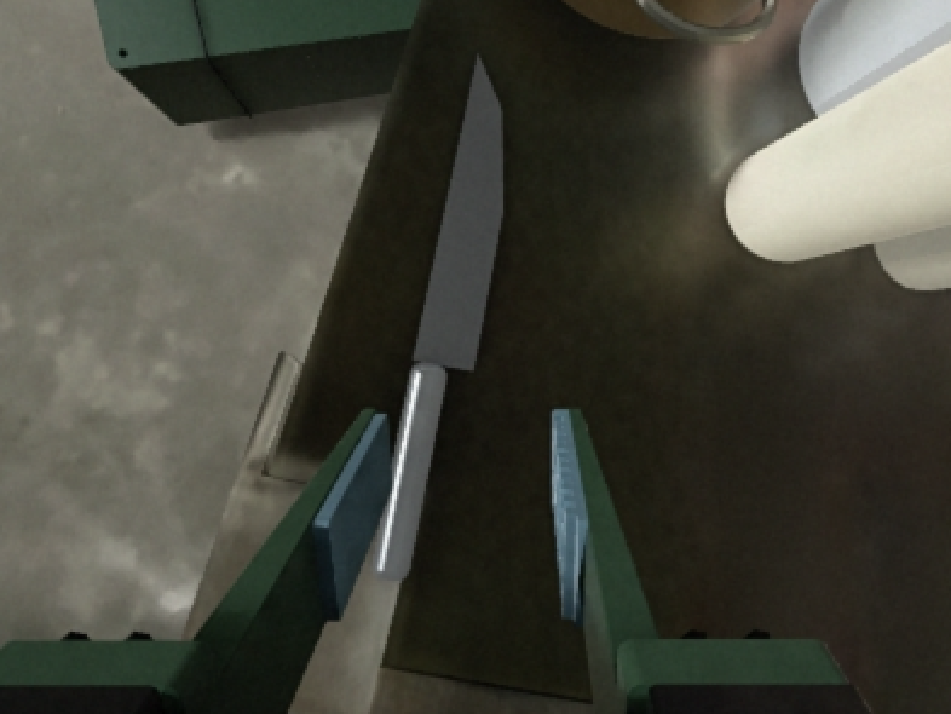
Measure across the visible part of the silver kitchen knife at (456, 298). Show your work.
True span: about 27.2 cm
Endpoints: (398, 580), (498, 99)
Span in pixels = sqrt((498 - 398)^2 + (580 - 99)^2) = 491 px
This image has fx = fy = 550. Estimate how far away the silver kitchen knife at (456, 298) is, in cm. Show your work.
Distance from the camera = focal length * true span / span in pixels = 550 * 27.2 / 491 = 30.5 cm
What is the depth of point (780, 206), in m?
0.29
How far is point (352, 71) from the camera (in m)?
0.89
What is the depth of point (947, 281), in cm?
33.0
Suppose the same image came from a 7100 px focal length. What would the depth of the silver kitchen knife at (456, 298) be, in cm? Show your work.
Distance from the camera = focal length * true span / span in pixels = 7100 * 27.2 / 491 = 393.3 cm
